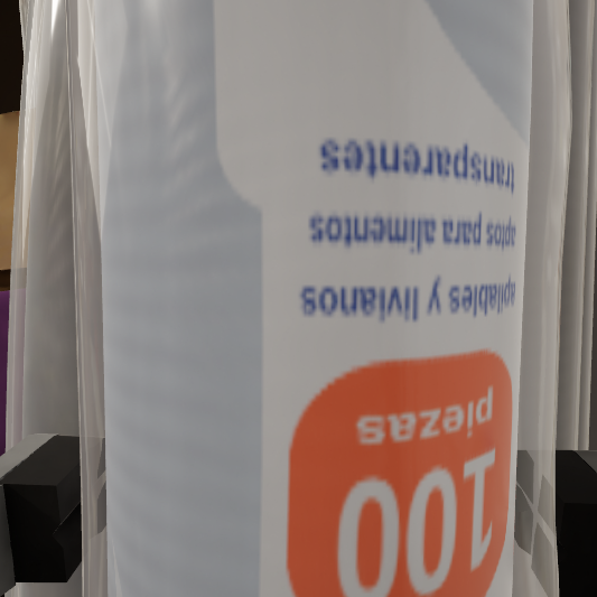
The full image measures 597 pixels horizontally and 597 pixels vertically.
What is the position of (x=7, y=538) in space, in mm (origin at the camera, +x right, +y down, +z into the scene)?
(-46, 37, 69)

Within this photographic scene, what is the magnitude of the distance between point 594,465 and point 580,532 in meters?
0.013

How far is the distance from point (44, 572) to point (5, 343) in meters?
0.288

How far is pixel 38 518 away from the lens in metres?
0.069

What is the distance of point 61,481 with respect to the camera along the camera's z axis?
2.70 inches

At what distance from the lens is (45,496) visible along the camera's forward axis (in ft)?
0.223

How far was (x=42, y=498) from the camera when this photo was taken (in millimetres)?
68

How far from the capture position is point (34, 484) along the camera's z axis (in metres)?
0.068

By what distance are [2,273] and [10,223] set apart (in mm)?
40

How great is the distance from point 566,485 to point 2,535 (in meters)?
0.089

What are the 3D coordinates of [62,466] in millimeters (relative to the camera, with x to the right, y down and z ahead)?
(-39, 28, 72)

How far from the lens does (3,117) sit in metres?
0.293

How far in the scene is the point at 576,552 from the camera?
64 mm

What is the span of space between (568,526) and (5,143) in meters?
0.367

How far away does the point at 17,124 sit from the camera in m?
0.292

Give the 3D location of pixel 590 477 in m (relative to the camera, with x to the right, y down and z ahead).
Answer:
(0.048, 0.029, 0.068)

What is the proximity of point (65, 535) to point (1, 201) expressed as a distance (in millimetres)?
307

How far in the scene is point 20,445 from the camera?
0.257 ft
